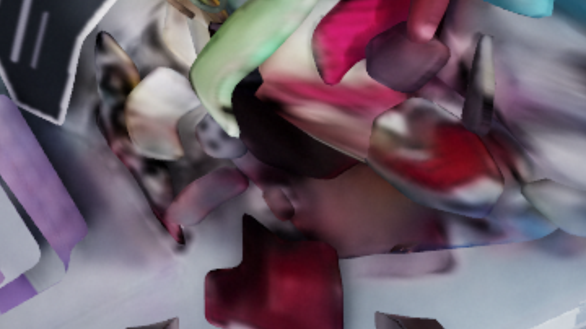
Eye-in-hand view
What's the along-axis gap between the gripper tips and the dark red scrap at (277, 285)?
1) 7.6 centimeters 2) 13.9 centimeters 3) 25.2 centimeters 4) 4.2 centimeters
4)
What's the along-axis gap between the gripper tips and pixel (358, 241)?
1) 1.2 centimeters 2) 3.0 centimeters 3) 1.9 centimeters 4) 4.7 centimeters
4)
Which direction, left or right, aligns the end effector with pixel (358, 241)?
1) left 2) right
2)
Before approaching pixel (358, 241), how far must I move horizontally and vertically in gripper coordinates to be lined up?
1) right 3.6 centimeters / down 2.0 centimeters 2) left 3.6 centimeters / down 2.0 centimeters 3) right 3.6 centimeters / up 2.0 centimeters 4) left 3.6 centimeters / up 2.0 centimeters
3)
